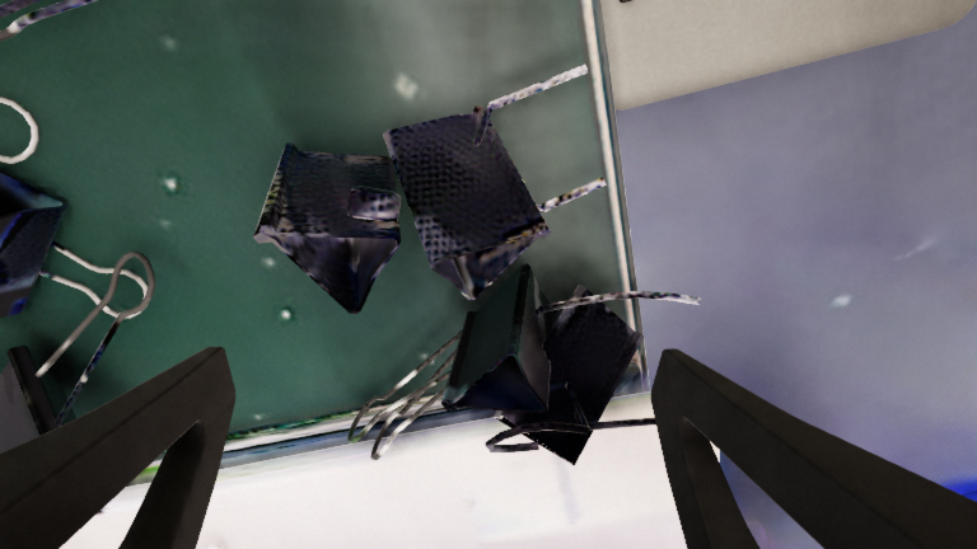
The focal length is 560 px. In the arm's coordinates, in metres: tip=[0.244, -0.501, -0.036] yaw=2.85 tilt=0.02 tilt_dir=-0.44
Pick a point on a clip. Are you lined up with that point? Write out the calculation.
Clip: pixel (528, 372)
Where the gripper would land: (452, 279)
Gap right in the image: about 0.023 m
Gap up in the image: about -0.032 m
Image right, in the arm's axes = (cos(yaw), sin(yaw)) = (cos(2.85), sin(2.85)) = (-0.958, 0.287)
Image up, in the arm's axes = (-sin(yaw), cos(yaw)) = (-0.287, -0.958)
Move = gap right * image right + gap up * image up = 0.023 * (-0.958, 0.287) + (-0.032) * (-0.287, -0.958) = (-0.013, 0.037) m
New position = tip + move = (0.244, -0.501) + (-0.013, 0.037) = (0.231, -0.464) m
Distance to move = sqrt((-0.013)^2 + 0.037^2) = 0.039 m
Lined up (within 0.02 m)? 0.039 >= 0.02, so no
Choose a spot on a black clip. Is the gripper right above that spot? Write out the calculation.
Black clip: pixel (24, 221)
Where the gripper would land: (452, 279)
Gap right in the image: about -0.129 m
Gap up in the image: about -0.004 m
Image right, in the arm's axes = (cos(yaw), sin(yaw)) = (cos(2.85), sin(2.85)) = (-0.958, 0.287)
Image up, in the arm's axes = (-sin(yaw), cos(yaw)) = (-0.287, -0.958)
Move = gap right * image right + gap up * image up = -0.129 * (-0.958, 0.287) + (-0.004) * (-0.287, -0.958) = (0.125, -0.033) m
New position = tip + move = (0.244, -0.501) + (0.125, -0.033) = (0.369, -0.534) m
Distance to move = sqrt(0.125^2 + (-0.033)^2) = 0.129 m
Lined up (within 0.02 m)? 0.129 >= 0.02, so no
